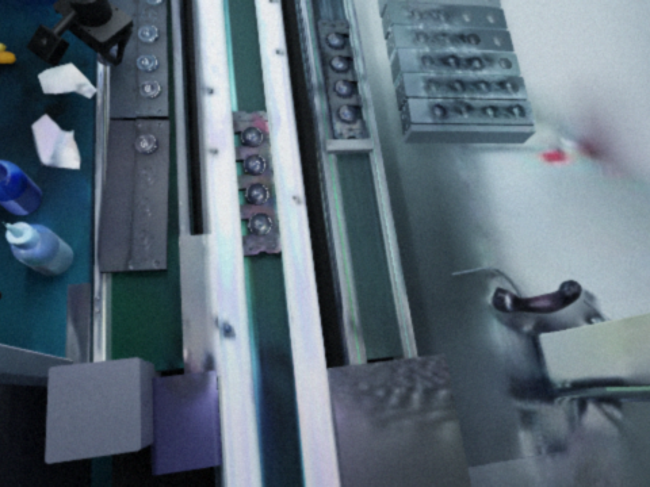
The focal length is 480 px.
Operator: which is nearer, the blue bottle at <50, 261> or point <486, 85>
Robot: the blue bottle at <50, 261>
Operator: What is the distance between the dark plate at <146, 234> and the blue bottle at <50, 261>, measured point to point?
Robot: about 5.5 inches
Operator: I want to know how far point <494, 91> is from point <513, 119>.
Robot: about 3.3 inches
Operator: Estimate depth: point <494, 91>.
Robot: about 45.2 inches
